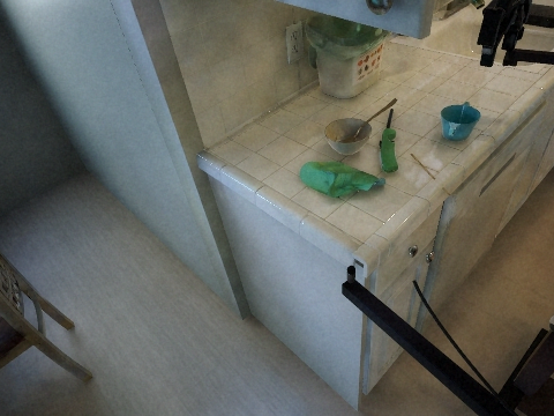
Query: Estimate the distance between the camera and the green lighter located at 386,145. I need it in centimeters. Reply in plain English.
Result: The camera sees the green lighter located at 386,145 at a depth of 104.1 cm.
Query: between the towel located at 332,173 and the point at 402,125 which is further from camera
Reply in plain English.
Result: Ranking the towel located at 332,173 and the point at 402,125 by depth, the farther comes out as the point at 402,125.
Query: How far into the scene is the bowl located at 347,130, counting from the camera in centimeters? Reply in plain English.
Result: The distance from the camera to the bowl located at 347,130 is 109.7 cm.
Query: Which is nearer in depth, the point at 192,4 or the point at 221,369? Reply in plain English.
Result: Between the point at 192,4 and the point at 221,369, the one more in the foreground is the point at 192,4.
